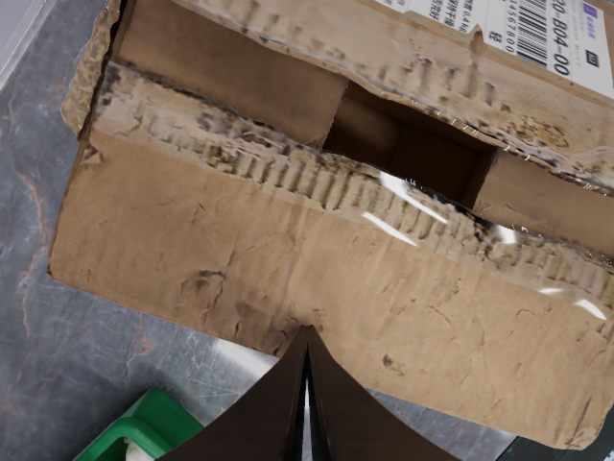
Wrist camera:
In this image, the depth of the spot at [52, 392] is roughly 31 centimetres.
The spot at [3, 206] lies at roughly 28 centimetres from the camera.
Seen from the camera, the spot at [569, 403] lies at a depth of 13 centimetres.
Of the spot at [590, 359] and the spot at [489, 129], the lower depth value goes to the spot at [489, 129].
